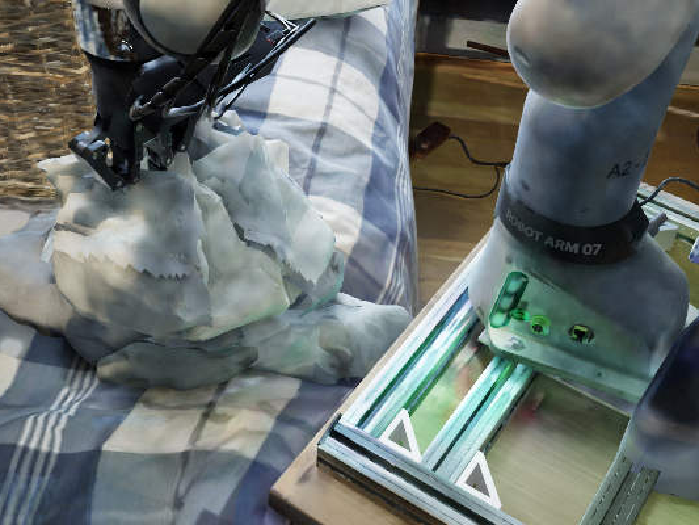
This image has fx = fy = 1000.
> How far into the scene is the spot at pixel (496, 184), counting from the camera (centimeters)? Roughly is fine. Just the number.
235
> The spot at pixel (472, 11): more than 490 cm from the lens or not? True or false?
False.
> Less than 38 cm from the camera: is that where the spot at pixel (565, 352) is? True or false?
False.
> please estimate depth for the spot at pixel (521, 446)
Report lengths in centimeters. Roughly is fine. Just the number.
92
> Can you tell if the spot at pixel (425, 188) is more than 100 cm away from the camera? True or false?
True.
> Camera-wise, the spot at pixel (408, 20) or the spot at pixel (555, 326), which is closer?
spot at pixel (555, 326)
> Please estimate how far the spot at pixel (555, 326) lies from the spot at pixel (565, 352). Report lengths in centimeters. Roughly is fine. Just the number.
3
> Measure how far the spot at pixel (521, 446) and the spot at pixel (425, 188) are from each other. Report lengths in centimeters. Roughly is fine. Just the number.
145
